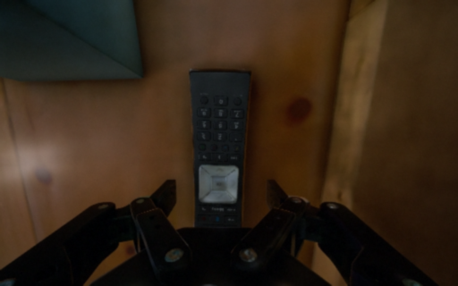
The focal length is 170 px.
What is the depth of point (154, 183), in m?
0.181
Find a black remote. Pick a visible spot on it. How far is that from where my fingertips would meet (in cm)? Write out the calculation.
Where the fingertips would meet: at (221, 186), depth ~ 16.1 cm
Black remote: at (231, 96), depth ~ 13.6 cm
Forward = object depth - fingertip depth = 13.6 - 16.1 = -2.5 cm
Right of the fingertips ~ 0.9 cm
Down from the fingertips ~ -7.7 cm
Distance = sqrt(forward**2 + right**2 + down**2) = sqrt((-2.5)**2 + 0.9**2 + (-7.7)**2) = 8.1 cm
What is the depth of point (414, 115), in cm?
9.1
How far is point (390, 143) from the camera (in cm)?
10.4
